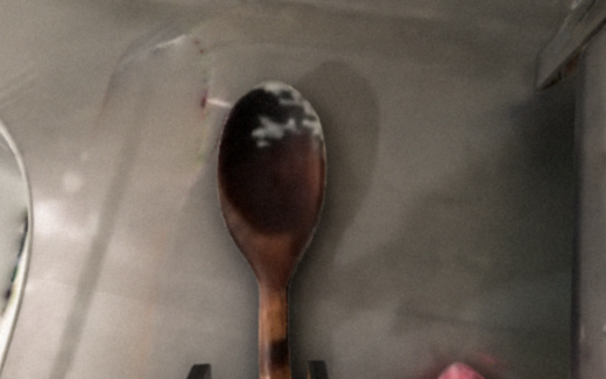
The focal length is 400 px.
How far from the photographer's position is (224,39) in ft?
0.776

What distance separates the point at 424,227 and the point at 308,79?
102 millimetres

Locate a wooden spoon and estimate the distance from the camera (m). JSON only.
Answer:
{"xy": [268, 163], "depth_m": 0.203}

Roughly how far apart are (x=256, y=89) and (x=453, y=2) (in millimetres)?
120

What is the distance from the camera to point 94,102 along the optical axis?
8.67 inches

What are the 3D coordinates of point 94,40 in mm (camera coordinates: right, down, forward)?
(-121, -84, 234)

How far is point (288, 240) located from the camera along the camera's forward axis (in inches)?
7.16

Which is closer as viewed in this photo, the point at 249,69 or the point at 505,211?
the point at 505,211

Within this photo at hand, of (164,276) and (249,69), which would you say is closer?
(164,276)

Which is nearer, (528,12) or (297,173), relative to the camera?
(297,173)

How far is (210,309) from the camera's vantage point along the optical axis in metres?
0.183

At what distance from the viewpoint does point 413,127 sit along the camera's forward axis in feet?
0.723

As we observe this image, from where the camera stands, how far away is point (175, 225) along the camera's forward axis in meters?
0.198

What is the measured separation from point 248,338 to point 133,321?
5.7cm

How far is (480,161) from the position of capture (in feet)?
0.704

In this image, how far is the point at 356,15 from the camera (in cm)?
23.8

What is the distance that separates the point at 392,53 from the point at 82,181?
18.2 cm

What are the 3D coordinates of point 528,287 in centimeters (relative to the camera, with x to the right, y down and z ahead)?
(10.6, 4.8, 19.2)
